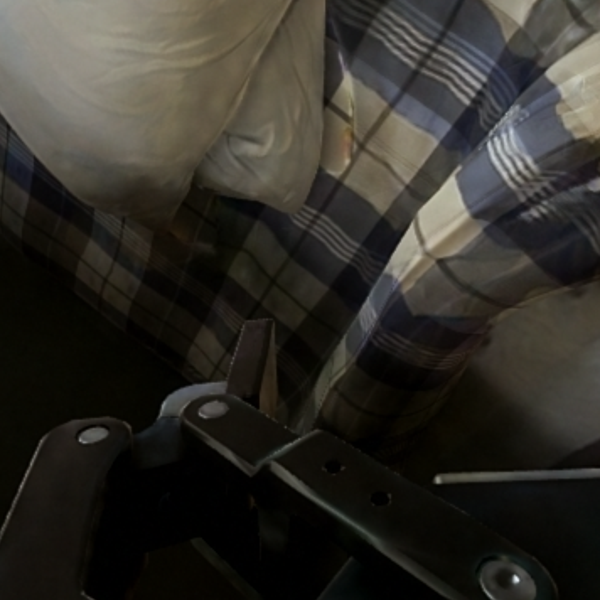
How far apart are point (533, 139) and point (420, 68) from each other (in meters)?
0.169

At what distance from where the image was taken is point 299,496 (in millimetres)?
86

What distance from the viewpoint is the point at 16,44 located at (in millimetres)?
761

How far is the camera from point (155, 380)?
4.954 ft

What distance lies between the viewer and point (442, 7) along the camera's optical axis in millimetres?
674

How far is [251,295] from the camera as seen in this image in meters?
1.091

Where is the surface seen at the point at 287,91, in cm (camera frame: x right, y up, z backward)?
(-1.2, 26.0, -74.9)

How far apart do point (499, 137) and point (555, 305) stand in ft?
1.013

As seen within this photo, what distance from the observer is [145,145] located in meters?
0.766

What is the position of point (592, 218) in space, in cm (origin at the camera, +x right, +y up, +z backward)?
(34.2, 9.8, -68.9)

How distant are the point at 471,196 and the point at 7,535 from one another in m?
0.672

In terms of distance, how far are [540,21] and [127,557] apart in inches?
26.48

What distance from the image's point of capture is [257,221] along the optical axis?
98.2cm

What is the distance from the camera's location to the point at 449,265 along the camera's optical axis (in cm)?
76.2

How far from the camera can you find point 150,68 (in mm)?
694

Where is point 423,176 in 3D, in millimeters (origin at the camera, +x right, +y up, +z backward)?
(165, 166, -791)
